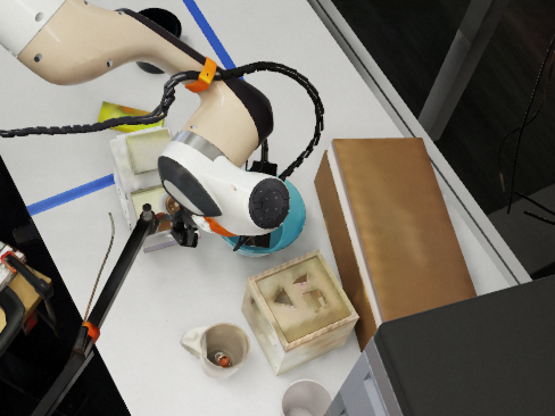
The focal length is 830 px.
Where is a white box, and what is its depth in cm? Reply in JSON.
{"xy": [124, 177], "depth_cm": 146.0}
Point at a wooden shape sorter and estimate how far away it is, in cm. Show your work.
Position in the image: (298, 318)
Edges: (288, 269), (318, 329)
Size in the image = √((318 − 288)² + (329 − 269)²) = 67 px
Physical size ≈ 12.0 cm
Depth = focal length × physical size / size in the image = 830 × 12.0 / 67 = 148.7 cm
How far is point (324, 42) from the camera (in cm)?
183.3
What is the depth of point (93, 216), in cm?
157.4
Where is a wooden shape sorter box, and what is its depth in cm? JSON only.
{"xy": [251, 306], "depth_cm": 144.9}
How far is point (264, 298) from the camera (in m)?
1.398
